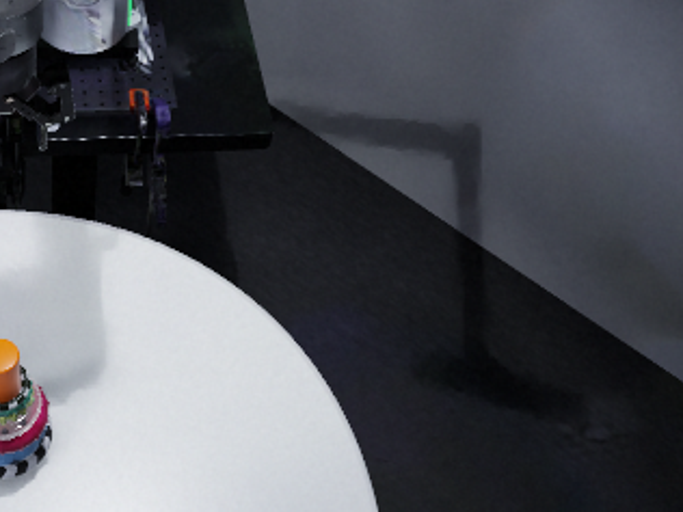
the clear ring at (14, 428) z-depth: 3.5 feet
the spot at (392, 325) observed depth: 8.9 feet
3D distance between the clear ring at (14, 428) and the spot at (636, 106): 5.6 feet
